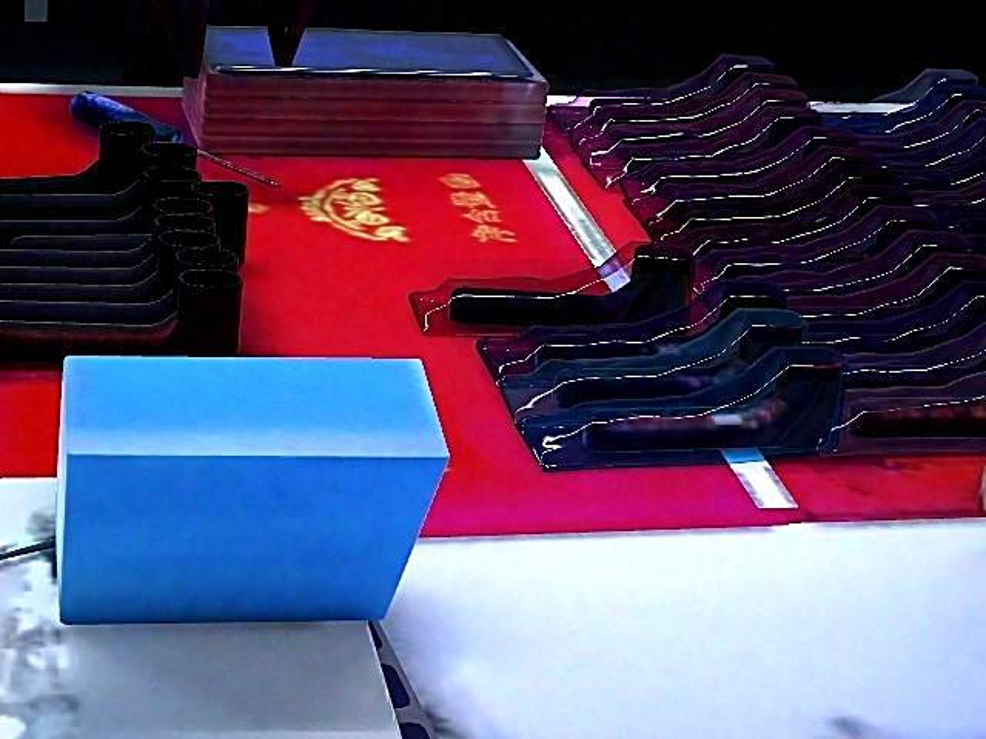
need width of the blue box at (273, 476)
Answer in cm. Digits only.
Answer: 14.5
